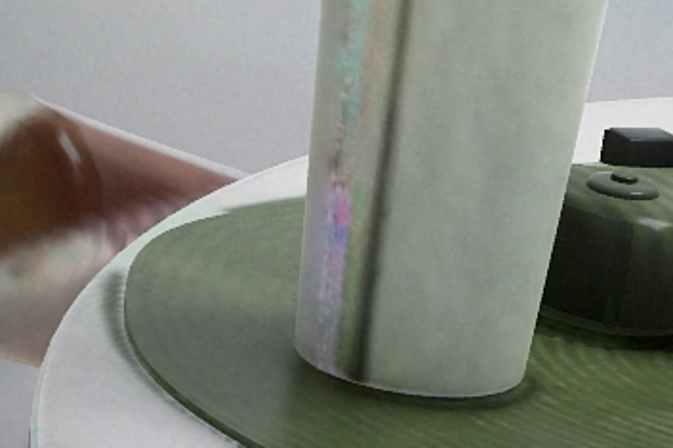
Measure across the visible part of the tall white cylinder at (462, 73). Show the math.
Actual span ≈ 7.1 cm
Edge pixels: (316, 55), (586, 89)
Apparent span = √((586 - 316)² + (89 - 55)²) = 272 px
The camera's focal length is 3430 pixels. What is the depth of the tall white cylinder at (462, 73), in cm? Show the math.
Depth = focal length · actual span / apparent span = 3430 · 7.1 / 272 = 89.5 cm
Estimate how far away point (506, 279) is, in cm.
89.6
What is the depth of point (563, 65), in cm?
88.6
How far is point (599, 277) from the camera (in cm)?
96.7
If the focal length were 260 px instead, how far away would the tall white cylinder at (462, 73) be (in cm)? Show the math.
Depth = focal length · actual span / apparent span = 260 · 7.1 / 272 = 6.8 cm
